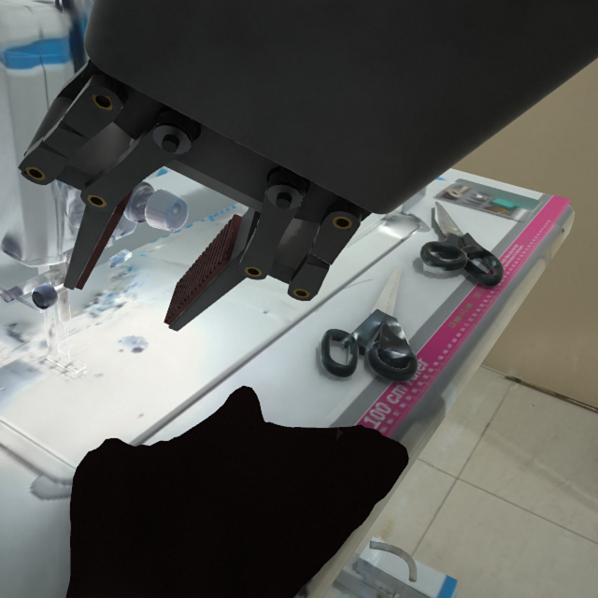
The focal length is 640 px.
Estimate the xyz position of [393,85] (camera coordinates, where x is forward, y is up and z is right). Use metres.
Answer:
(0.138, 0.046, 0.021)

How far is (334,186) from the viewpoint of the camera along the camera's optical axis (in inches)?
6.72

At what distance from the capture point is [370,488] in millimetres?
349

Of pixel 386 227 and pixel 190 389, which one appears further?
pixel 386 227

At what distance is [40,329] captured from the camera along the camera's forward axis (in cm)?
45.7

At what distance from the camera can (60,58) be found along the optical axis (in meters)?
0.306

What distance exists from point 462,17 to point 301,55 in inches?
1.33

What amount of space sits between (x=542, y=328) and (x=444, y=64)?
5.478 ft

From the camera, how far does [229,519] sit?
303 millimetres

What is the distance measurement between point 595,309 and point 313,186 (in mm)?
1582

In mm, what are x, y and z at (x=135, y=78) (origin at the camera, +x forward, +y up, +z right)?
(151, 52, -39)

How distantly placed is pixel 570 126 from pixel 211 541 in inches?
56.27

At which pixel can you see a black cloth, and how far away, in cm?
[191,493], 31.8 cm

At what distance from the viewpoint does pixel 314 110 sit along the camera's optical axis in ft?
0.487

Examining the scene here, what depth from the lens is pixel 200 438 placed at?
1.145ft

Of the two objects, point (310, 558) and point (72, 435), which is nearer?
point (310, 558)

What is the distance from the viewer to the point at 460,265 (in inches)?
23.18

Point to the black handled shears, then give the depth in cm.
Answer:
[462,253], 60.4 cm

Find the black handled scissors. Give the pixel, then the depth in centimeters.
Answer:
(363, 339), 47.2 centimeters

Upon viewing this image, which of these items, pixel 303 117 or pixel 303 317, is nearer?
pixel 303 117
